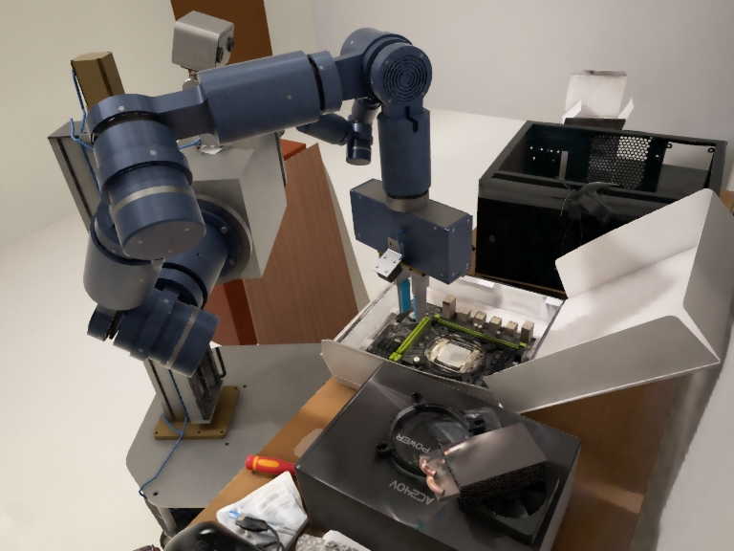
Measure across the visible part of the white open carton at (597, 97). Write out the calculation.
True span ≈ 13.3 cm
Endpoints: (566, 94), (632, 101)
Span in pixels = √((632 − 566)² + (101 − 94)²) = 66 px
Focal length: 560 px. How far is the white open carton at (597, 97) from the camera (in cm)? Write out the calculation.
Distance from the camera = focal length × true span / span in pixels = 560 × 13.3 / 66 = 112.8 cm
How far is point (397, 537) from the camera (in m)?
0.532
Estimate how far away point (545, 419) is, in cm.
73.4
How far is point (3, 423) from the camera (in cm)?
206.6
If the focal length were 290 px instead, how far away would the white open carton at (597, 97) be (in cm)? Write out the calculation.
Distance from the camera = focal length × true span / span in pixels = 290 × 13.3 / 66 = 58.4 cm
